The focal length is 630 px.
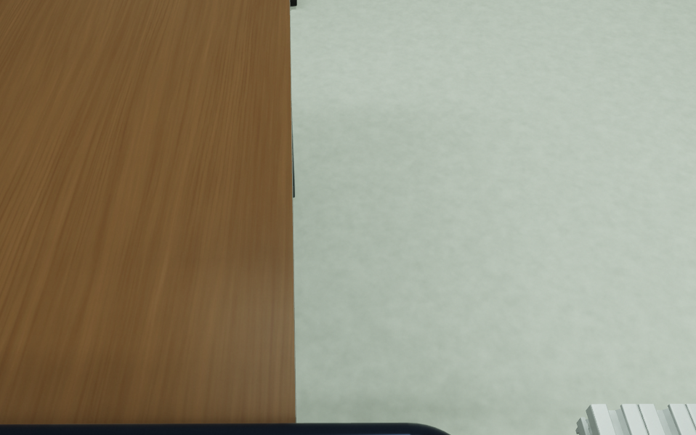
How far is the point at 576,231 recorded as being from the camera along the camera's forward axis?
130.7cm

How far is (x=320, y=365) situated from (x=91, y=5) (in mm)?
746

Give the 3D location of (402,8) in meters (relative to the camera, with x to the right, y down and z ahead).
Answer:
(0.158, -0.611, 1.863)

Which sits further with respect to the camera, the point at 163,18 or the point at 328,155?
the point at 328,155

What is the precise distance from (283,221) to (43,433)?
0.17 meters

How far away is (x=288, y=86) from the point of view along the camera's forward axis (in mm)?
421

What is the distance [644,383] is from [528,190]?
1.519 feet

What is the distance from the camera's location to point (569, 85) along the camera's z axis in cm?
163.5

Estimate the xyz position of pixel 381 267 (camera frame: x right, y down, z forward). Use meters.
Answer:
(0.063, 0.098, 1.226)

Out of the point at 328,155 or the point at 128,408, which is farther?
the point at 328,155

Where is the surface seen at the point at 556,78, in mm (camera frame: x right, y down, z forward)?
(530, -354, 1651)

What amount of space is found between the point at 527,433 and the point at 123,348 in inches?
34.46

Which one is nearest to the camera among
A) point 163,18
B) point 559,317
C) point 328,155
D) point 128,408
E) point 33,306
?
point 128,408

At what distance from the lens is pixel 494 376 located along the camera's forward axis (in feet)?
3.54

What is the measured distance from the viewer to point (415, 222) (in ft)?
4.29

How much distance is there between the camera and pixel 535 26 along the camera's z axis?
1.81m

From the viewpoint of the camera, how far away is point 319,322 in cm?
113.6

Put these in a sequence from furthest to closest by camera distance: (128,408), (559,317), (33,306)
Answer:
(559,317), (33,306), (128,408)

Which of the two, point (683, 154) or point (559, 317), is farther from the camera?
point (683, 154)

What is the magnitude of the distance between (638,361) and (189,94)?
0.98 m

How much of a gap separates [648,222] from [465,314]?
0.47m

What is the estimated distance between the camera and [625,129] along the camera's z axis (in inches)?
60.04

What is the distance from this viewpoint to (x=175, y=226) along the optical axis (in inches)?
13.20
